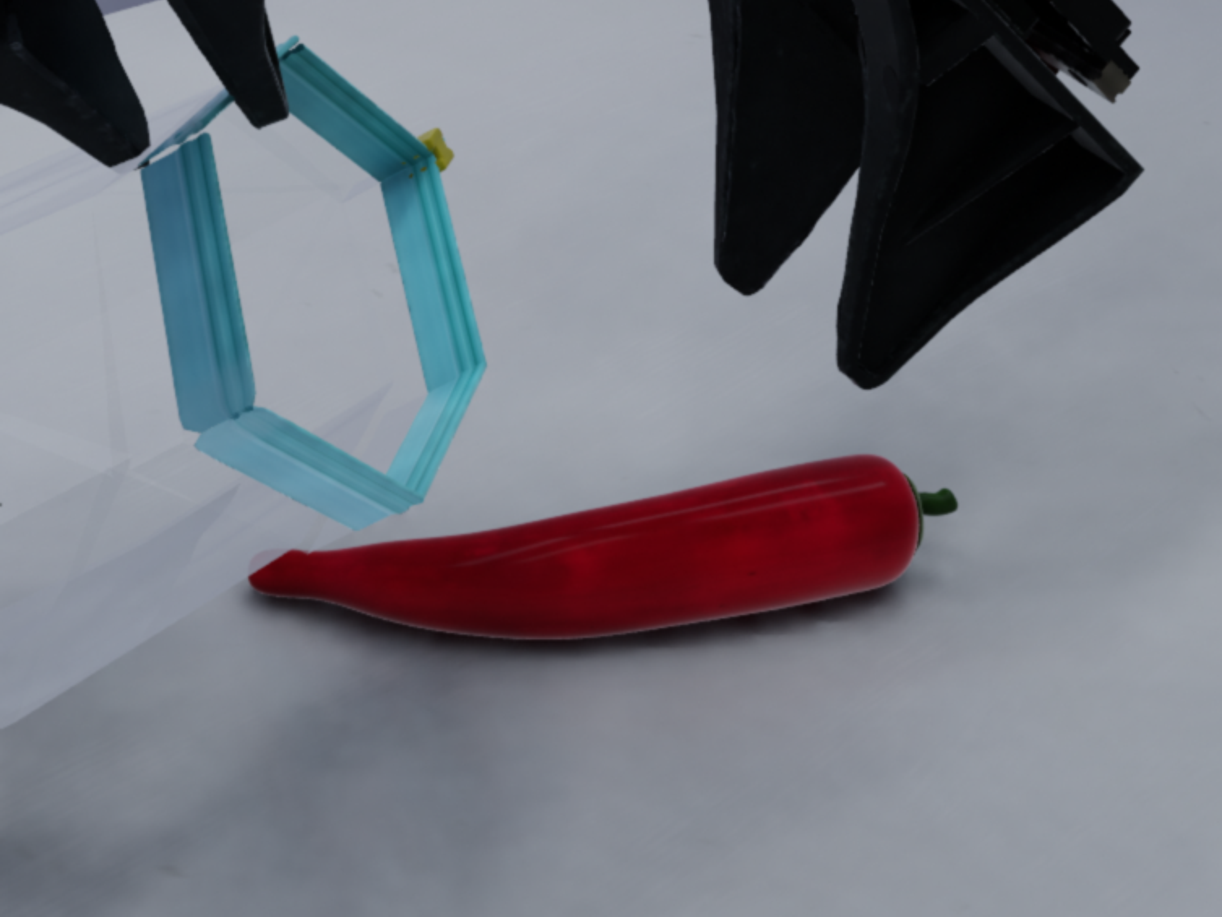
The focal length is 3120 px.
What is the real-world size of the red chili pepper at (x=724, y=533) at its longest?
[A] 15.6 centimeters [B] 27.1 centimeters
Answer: [A] 15.6 centimeters
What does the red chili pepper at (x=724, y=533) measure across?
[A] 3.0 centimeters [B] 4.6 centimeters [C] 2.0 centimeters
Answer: [A] 3.0 centimeters
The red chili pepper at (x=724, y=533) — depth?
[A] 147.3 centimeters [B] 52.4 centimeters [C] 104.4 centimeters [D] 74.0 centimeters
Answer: [D] 74.0 centimeters
